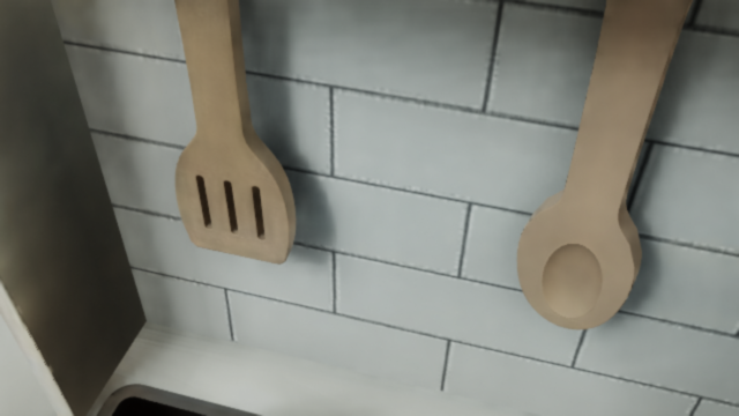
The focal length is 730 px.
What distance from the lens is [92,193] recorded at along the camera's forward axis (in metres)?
0.29

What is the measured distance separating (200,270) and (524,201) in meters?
0.15

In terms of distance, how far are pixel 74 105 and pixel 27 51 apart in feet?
0.11

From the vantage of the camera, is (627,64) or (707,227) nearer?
(627,64)

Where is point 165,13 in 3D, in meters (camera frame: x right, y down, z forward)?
(-0.065, -0.062, 0.233)

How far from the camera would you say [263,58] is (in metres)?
0.23

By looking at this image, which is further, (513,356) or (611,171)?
(513,356)

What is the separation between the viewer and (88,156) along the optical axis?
0.28 m

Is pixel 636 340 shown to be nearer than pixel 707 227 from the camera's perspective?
No

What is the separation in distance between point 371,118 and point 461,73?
3.5 cm

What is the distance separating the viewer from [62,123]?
260 millimetres

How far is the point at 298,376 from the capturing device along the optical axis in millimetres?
330

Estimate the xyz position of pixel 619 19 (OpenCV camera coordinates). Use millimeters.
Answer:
(59, -44, 172)

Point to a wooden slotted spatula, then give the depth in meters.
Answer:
(226, 165), 0.236 meters

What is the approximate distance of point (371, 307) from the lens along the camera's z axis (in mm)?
300

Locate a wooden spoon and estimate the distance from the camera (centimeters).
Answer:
(573, 232), 21.7 centimeters

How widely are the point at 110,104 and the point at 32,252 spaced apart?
0.194ft

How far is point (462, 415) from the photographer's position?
31.6 centimetres

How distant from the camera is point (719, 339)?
0.26 meters
